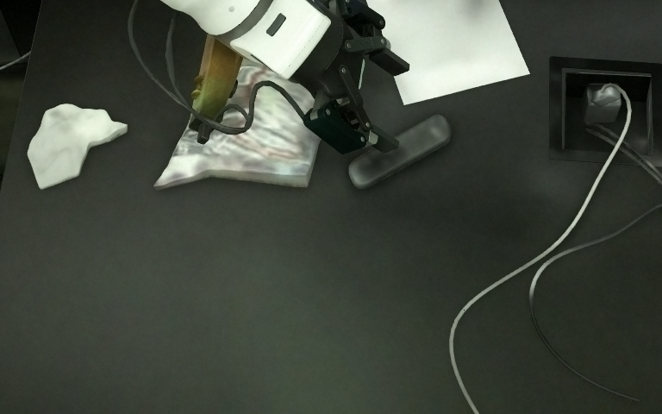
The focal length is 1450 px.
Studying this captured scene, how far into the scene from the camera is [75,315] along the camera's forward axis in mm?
1412

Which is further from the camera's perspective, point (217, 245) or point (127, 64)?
point (127, 64)

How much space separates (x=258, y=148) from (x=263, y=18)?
235 millimetres

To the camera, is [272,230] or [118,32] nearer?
[272,230]

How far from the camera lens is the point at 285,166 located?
1443 mm

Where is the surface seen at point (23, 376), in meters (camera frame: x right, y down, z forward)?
(-0.292, 0.161, 1.385)

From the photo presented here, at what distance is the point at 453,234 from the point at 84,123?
396mm

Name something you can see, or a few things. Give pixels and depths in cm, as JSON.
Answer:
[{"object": "dark grey rounded bar", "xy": [386, 164], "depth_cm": 145.8}]

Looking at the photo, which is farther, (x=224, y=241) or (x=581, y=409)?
(x=224, y=241)

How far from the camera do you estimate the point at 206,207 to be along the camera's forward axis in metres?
1.46

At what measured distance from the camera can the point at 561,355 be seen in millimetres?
1369

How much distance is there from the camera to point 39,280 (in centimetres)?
143.1

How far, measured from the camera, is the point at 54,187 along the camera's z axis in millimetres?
1480

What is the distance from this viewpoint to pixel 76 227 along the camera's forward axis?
4.781ft

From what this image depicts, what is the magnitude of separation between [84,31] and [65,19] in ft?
0.09

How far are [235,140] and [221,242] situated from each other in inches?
4.10

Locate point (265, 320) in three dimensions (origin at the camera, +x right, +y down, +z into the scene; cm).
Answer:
(-6.3, 10.9, 140.0)

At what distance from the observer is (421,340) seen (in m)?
1.38
